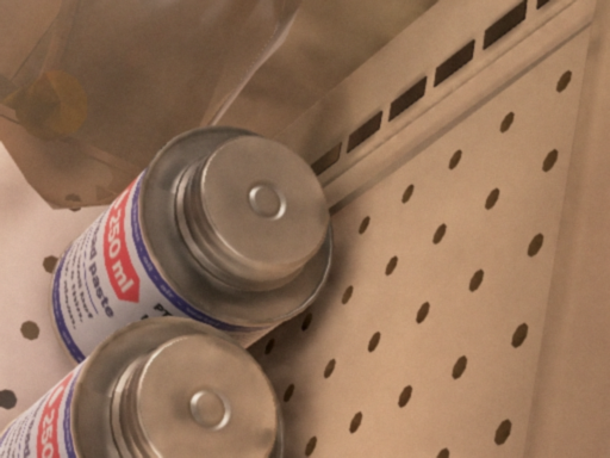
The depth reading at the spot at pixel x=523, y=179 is 41.4cm.
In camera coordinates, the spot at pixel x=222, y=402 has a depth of 43.9cm.
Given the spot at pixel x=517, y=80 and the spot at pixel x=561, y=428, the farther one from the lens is the spot at pixel x=517, y=80.
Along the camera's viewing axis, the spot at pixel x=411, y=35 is 51.6cm out.
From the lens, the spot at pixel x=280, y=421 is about 46.5cm away.
